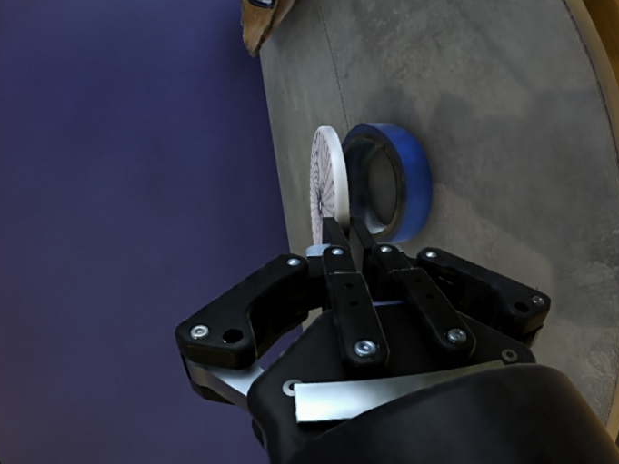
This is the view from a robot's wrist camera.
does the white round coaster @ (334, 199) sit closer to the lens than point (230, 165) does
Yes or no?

yes

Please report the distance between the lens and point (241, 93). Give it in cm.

approximately 51.4 cm

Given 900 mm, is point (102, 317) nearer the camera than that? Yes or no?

yes

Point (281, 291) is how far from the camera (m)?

approximately 0.121 m

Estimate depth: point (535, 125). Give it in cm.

approximately 13.1 cm

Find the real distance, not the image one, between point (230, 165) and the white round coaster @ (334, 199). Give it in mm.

approximately 375 mm

